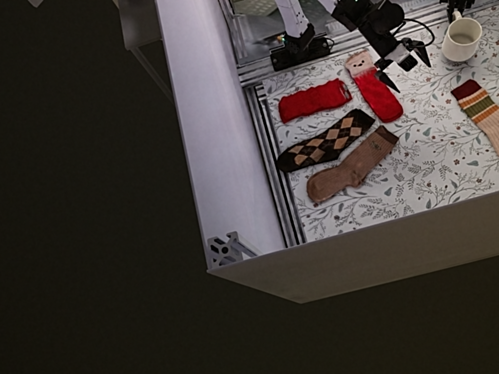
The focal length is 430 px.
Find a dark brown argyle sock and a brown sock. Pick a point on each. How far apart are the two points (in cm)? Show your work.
Dark brown argyle sock: pixel (325, 146), depth ≈ 137.0 cm
Brown sock: pixel (372, 145), depth ≈ 134.1 cm
Offset across the image ≈ 14.1 cm
Depth offset = 137.0 - 134.1 = 2.9 cm
Total distance = √(offset across the image² + depth offset²) = √(14.1² + 2.9²) = 14.4 cm
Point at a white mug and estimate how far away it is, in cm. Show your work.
Pixel: (457, 48)
Edges: (446, 32), (478, 43)
Span in pixels = √((478 - 446)² + (43 - 32)²) = 34 px
Actual span ≈ 9.7 cm
Depth = focal length × actual span / span in pixels = 430 × 9.7 / 34 = 122.7 cm
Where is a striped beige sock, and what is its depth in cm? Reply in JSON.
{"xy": [469, 94], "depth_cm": 132.4}
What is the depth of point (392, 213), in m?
1.276
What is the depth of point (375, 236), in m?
0.426
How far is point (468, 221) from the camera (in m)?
0.478
